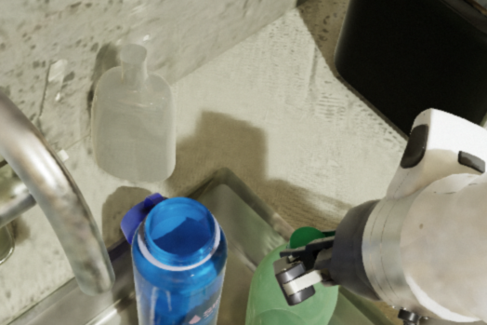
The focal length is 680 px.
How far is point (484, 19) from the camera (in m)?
0.69
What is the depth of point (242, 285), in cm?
90.4
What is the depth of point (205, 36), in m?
0.84
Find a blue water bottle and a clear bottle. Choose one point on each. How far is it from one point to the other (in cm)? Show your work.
Blue water bottle: pixel (169, 291), depth: about 63.3 cm
Clear bottle: pixel (135, 103), depth: about 66.8 cm
Gap in the image plane: about 18.7 cm
Depth gap = 66.8 - 63.3 = 3.5 cm
Straight-line distance = sqrt(gap in the image plane^2 + depth gap^2) = sqrt(18.7^2 + 3.5^2) = 19.0 cm
